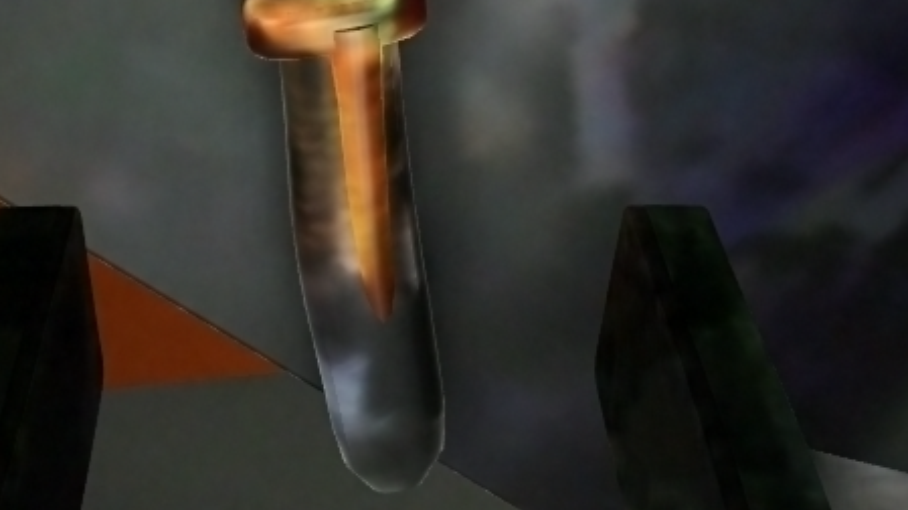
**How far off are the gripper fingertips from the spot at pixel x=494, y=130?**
roughly 10.0 centimetres

